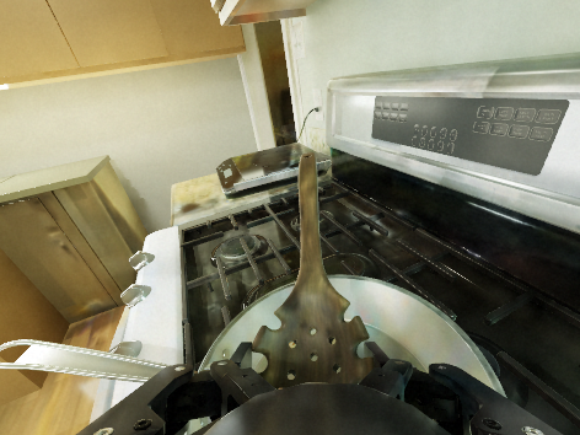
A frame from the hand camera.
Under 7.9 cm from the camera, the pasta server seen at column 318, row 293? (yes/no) no
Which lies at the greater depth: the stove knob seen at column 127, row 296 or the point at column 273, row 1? the point at column 273, row 1
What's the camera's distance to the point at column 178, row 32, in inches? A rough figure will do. ~63 in
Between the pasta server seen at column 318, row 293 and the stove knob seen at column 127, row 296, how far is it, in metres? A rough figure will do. ~0.42 m
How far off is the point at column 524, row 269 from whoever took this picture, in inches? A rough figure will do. ~14 in
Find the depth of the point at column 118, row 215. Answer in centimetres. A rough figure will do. ~177 cm
